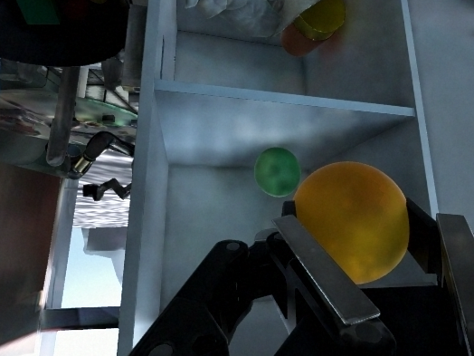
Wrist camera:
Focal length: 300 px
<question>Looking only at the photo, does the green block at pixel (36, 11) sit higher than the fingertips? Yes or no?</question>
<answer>yes</answer>
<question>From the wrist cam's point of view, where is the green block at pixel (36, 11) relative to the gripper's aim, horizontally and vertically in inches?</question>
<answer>10.7 inches to the left, 5.3 inches up</answer>
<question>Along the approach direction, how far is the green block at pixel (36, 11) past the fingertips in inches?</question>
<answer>6.1 inches</answer>
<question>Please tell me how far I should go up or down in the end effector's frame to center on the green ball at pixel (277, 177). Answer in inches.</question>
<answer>1.6 inches down</answer>
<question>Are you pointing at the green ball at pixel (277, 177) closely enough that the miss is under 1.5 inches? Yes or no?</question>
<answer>no</answer>
